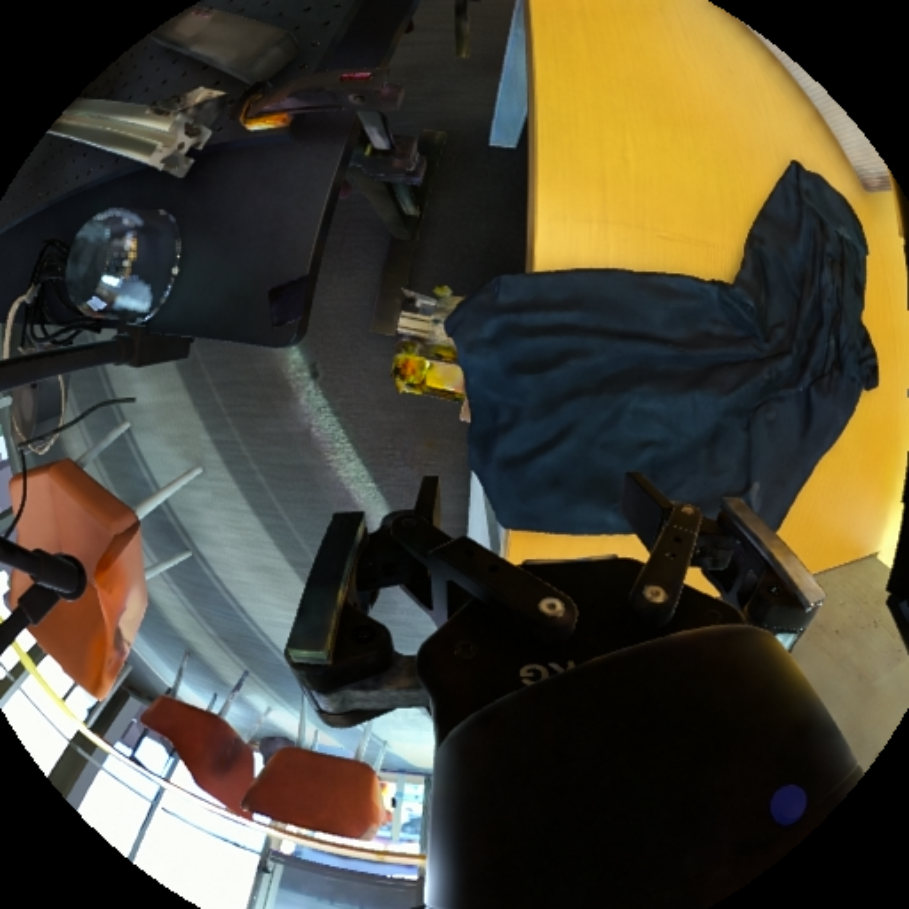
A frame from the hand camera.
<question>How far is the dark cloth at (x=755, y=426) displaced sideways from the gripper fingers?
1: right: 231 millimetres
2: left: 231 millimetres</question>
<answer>1</answer>
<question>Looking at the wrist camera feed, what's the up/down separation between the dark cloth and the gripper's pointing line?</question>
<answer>up: 11 millimetres</answer>
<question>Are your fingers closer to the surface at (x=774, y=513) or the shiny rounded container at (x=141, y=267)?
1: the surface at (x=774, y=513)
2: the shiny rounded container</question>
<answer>2</answer>
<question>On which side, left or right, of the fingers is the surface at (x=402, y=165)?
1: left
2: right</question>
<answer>1</answer>
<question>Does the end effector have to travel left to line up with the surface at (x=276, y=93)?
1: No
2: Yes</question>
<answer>2</answer>
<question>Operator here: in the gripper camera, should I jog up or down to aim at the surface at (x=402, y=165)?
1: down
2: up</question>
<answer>2</answer>
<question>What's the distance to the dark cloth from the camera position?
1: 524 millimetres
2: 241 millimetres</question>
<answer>2</answer>
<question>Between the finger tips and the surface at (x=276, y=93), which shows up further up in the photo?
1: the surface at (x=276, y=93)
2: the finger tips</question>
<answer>1</answer>
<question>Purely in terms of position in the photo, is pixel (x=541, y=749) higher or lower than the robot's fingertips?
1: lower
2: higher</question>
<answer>1</answer>
